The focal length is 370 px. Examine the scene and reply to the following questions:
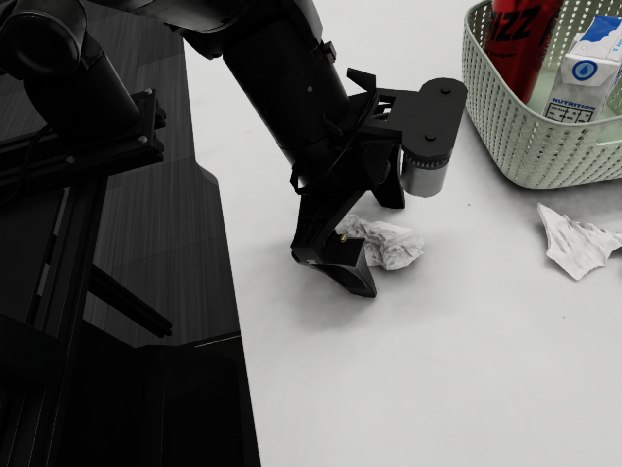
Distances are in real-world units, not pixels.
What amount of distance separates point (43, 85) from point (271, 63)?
34.6cm

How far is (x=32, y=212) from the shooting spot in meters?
0.472

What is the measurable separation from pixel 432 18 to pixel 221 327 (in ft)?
3.172

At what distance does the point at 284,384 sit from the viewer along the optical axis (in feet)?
0.937

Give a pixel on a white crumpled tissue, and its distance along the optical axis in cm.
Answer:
(565, 237), 29.8 cm

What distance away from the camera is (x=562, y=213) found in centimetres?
32.9

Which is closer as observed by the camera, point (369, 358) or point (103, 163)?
point (369, 358)

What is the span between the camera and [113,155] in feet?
1.502

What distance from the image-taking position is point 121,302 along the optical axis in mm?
731

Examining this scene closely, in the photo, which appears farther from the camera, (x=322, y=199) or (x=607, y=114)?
(x=607, y=114)

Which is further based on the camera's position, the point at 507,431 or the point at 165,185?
the point at 165,185

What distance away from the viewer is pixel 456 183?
0.370m

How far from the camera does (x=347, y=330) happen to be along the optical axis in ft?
0.989

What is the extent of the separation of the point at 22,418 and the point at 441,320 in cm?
37.3

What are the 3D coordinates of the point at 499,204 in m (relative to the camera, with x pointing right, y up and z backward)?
(0.175, 0.027, -0.346)

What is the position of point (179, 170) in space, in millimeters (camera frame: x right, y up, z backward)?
(-573, 272, -1629)

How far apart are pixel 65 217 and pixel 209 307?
0.780 m

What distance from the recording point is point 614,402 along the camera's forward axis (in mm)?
242
